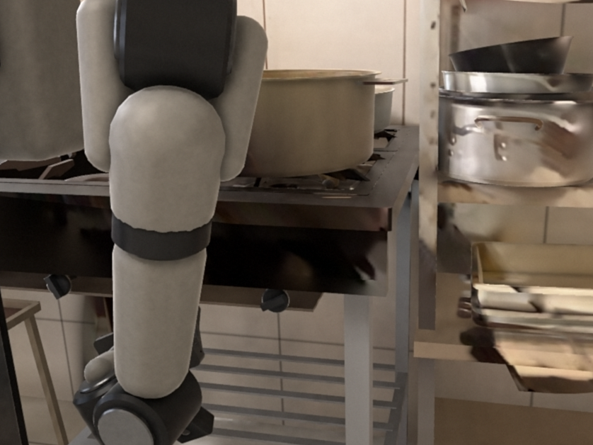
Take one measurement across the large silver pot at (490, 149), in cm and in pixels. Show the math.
Real size ≈ 15.3 cm
Edge pixels: (525, 92), (525, 186)
Apparent size = 186 - 92 = 94 px
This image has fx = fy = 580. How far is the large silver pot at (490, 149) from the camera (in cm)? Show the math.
Depth = focal length · real size / apparent size = 580 · 15.3 / 94 = 94.4 cm
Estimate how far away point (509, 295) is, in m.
1.079
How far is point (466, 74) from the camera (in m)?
1.002
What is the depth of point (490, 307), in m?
1.092
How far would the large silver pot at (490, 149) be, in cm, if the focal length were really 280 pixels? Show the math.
Depth = focal length · real size / apparent size = 280 · 15.3 / 94 = 45.6 cm
